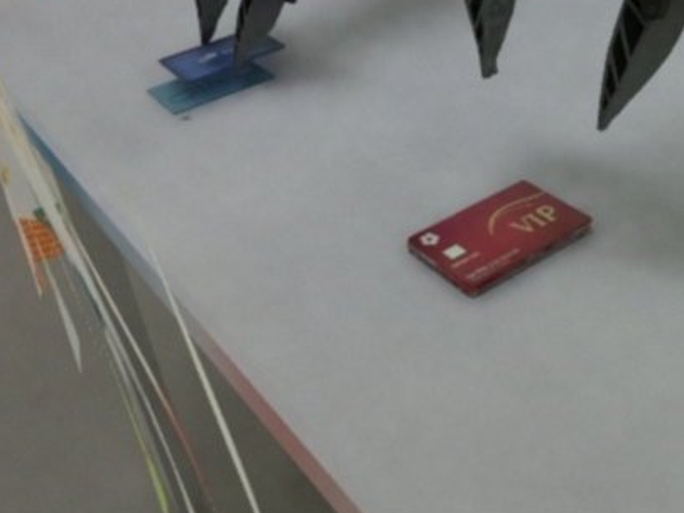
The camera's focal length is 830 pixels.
(1) Hey, which is nearer the camera, the red card located at (519, 221) or pixel (97, 188)?
Solution: red card located at (519, 221)
(2) When you look at this picture and think about how far things are from the camera, which would you say is nearer, the blue card located at (211, 59) or pixel (200, 458)?
Solution: blue card located at (211, 59)
(3) Give the 3D distance separating the red card located at (519, 221) and pixel (492, 346). Use centimetres. Number only.
Solution: 9
(4) what depth is pixel (392, 73) at
Use centimetres. Number only.
Solution: 62
(5) Which one is closer up, pixel (48, 512) or pixel (492, 346)?
Solution: pixel (492, 346)
